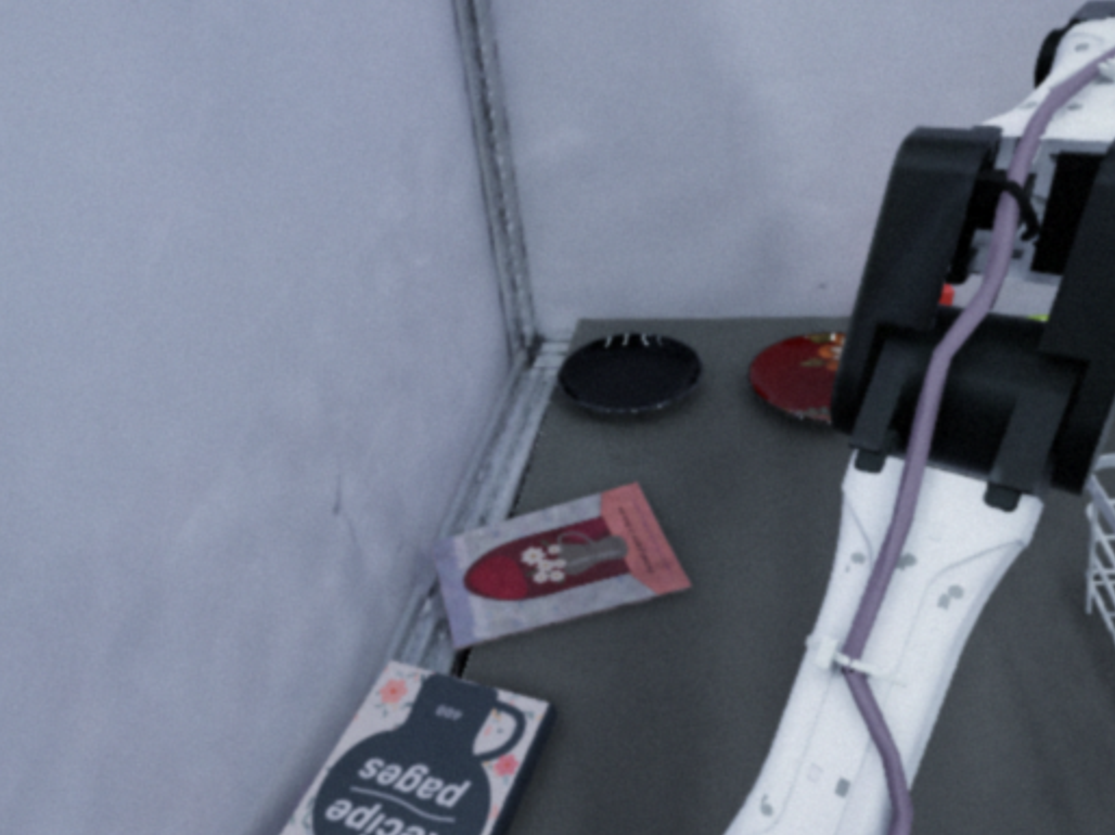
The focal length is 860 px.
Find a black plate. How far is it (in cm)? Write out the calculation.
Pixel: (662, 367)
Endpoints: (558, 375), (702, 375)
Size in pixels = 702 - 558 = 144 px
Physical size ~ 15.0 cm
Distance = focal length * physical size / size in pixels = 860 * 15.0 / 144 = 89.6 cm
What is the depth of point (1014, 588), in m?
0.639
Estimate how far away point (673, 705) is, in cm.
61.1
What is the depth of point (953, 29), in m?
0.772
